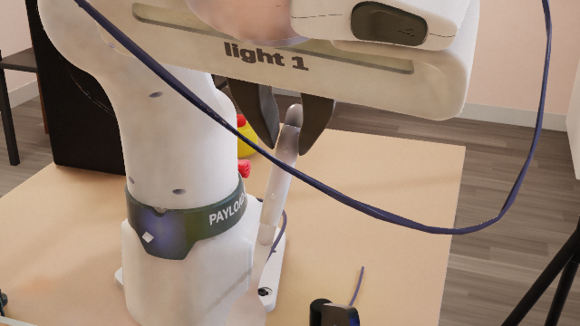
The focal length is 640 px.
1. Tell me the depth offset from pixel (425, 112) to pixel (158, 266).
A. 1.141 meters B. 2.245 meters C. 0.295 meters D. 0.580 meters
C.
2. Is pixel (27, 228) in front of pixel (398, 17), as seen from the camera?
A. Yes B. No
B.
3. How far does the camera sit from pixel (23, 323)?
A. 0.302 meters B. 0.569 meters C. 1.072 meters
B.
